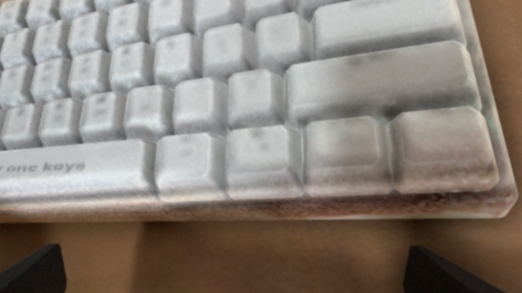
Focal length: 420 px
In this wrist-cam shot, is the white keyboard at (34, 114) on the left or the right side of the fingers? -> Left.
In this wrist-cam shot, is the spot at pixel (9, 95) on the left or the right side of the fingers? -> Left.
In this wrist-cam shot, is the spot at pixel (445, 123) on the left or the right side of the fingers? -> Right.
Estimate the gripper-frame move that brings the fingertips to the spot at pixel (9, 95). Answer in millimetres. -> 92 mm left; 17 mm up; 74 mm forward.
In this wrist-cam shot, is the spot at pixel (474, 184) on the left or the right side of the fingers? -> Right.
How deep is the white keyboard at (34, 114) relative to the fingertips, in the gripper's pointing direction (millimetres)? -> 63 mm.
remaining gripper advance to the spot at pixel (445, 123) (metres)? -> 0.012 m.
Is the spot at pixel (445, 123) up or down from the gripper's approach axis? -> Up.
